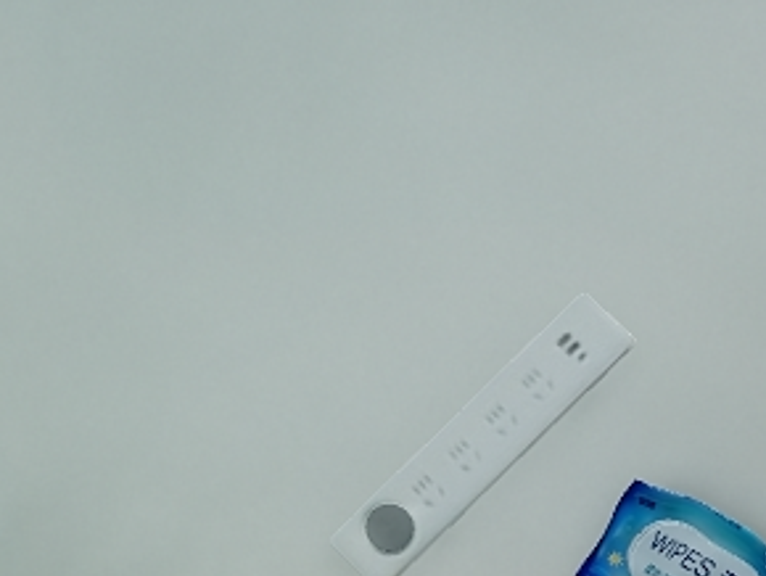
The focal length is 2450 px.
The overall length of the white power strip @ (x=368, y=545) works out to 0.30 m.
In reality, the white power strip @ (x=368, y=545) is 0.06 m wide.
The photo places the white power strip @ (x=368, y=545) at a depth of 2.00 m.
